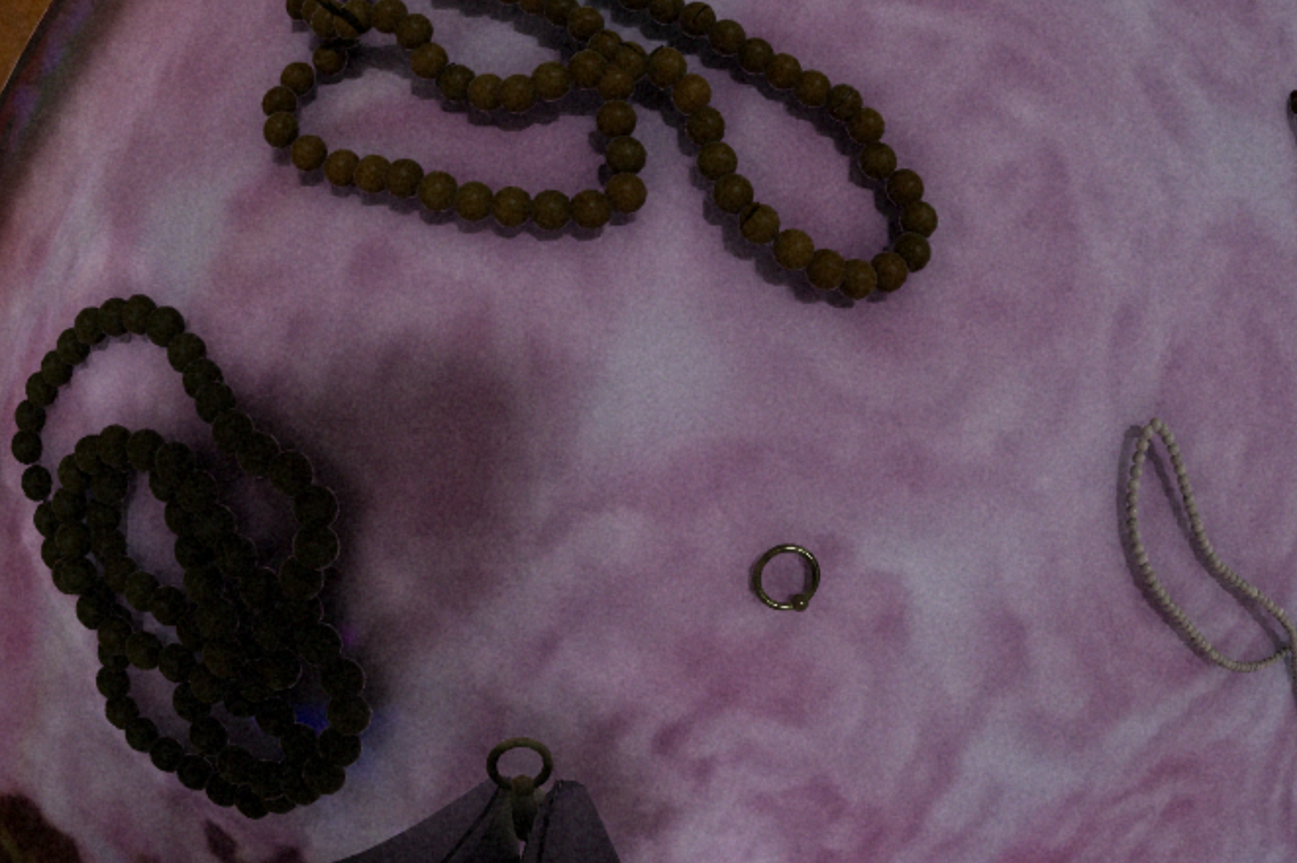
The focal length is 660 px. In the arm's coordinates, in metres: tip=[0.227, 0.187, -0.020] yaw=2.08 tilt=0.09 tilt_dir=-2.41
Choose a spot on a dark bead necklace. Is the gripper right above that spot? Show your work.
Dark bead necklace: at (254, 787)
Spot straight below the gripper: (554, 713)
Error right in the picture ≈ -0.059 m
Error up in the picture ≈ -0.020 m
Picture right, in the arm's axes = (cos(yaw), sin(yaw)) = (cos(2.08), sin(2.08)) = (-0.487, 0.873)
Picture up, in the arm's axes = (-sin(yaw), cos(yaw)) = (-0.873, -0.487)
Move = error right × picture right + error up × picture up = -0.059 × (-0.487, 0.873) + (-0.020) × (-0.873, -0.487) = (0.046, -0.042) m
Goal = tip + move = (0.227, 0.187) + (0.046, -0.042) = (0.273, 0.145) m
Length of the move = √(0.046² + (-0.042)²) = 0.062 m
Lined up (within 0.02 m)? 0.062 ≥ 0.02, so no
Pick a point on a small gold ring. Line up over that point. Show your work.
Small gold ring: at (799, 603)
Spot straight below the gripper: (554, 713)
Error right in the picture ≈ 0.044 m
Error up in the picture ≈ 0.023 m
Picture right, in the arm's axes = (cos(yaw), sin(yaw)) = (cos(2.08), sin(2.08)) = (-0.487, 0.873)
Picture up, in the arm's axes = (-sin(yaw), cos(yaw)) = (-0.873, -0.487)
Move = error right × picture right + error up × picture up = 0.044 × (-0.487, 0.873) + 0.023 × (-0.873, -0.487) = (-0.042, 0.027) m
Goal = tip + move = (0.227, 0.187) + (-0.042, 0.027) = (0.185, 0.214) m
Length of the move = √((-0.042)² + 0.027²) = 0.050 m
Lined up before the move (within 0.02 m)? 0.050 ≥ 0.02, so no
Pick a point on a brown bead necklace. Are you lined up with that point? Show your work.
Brown bead necklace: at (613, 75)
Spot straight below the gripper: (554, 713)
Error right in the picture ≈ 0.010 m
Error up in the picture ≈ 0.117 m
Picture right, in the arm's axes = (cos(yaw), sin(yaw)) = (cos(2.08), sin(2.08)) = (-0.487, 0.873)
Picture up, in the arm's axes = (-sin(yaw), cos(yaw)) = (-0.873, -0.487)
Move = error right × picture right + error up × picture up = 0.010 × (-0.487, 0.873) + 0.117 × (-0.873, -0.487) = (-0.107, -0.048) m
Goal = tip + move = (0.227, 0.187) + (-0.107, -0.048) = (0.120, 0.139) m
Length of the move = √((-0.107)² + (-0.048)²) = 0.117 m
Lined up (within 0.02 m)? 0.117 ≥ 0.02, so no
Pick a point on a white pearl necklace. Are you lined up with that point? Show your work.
White pearl necklace: at (1237, 665)
Spot straight below the gripper: (554, 713)
Error right in the picture ≈ 0.177 m
Error up in the picture ≈ -0.015 m (measured in the arm's xy plane; from this camera angle, the point appears above the landing spot)
Picture right, in the arm's axes = (cos(yaw), sin(yaw)) = (cos(2.08), sin(2.08)) = (-0.487, 0.873)
Picture up, in the arm's axes = (-sin(yaw), cos(yaw)) = (-0.873, -0.487)
Move = error right × picture right + error up × picture up = 0.177 × (-0.487, 0.873) + (-0.015) × (-0.873, -0.487) = (-0.073, 0.162) m
Goal = tip + move = (0.227, 0.187) + (-0.073, 0.162) = (0.154, 0.349) m
Length of the move = √((-0.073)² + 0.162²) = 0.178 m
Lined up (within 0.02 m)? 0.178 ≥ 0.02, so no
